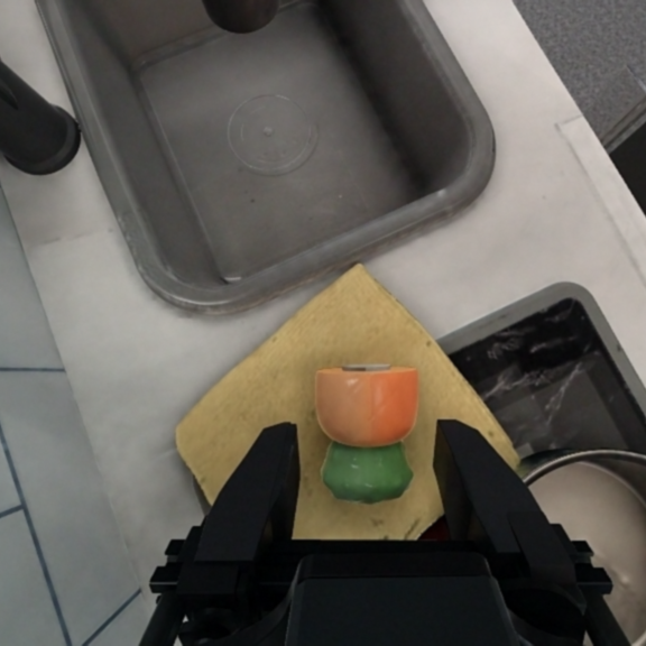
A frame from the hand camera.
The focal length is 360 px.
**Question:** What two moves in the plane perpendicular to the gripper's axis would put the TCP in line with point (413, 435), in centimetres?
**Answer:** 1.8 centimetres right and 1.2 centimetres down

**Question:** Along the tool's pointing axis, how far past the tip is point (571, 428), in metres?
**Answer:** 0.028 metres

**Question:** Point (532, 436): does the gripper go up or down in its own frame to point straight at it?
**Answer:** Down

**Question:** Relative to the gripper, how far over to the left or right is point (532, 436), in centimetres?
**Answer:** 7.0 centimetres right

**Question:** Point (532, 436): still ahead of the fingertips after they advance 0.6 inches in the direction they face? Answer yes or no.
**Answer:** Yes

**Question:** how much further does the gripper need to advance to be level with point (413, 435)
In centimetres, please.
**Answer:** 2.2 centimetres

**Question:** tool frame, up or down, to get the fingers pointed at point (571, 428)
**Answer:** Down

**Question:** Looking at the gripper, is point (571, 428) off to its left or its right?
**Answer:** Right

